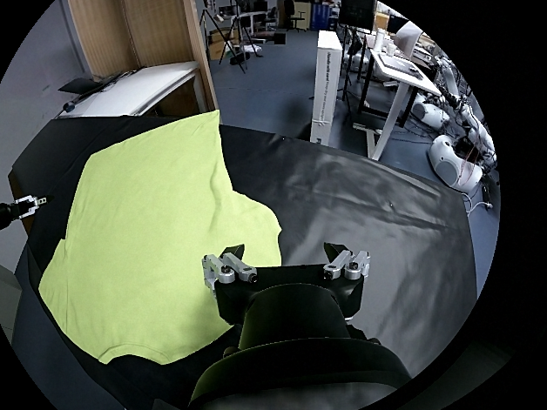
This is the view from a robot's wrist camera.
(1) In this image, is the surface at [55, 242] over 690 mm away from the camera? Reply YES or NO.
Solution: NO
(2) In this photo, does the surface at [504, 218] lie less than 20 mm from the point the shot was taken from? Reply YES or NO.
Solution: YES
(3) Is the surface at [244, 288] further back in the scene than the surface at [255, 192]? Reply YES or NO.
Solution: NO
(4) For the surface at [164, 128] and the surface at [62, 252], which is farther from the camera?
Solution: The surface at [164, 128], by depth.
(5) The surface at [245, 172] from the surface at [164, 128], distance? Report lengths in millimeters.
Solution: roughly 327 mm
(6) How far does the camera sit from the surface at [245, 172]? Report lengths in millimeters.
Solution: Around 412 mm.
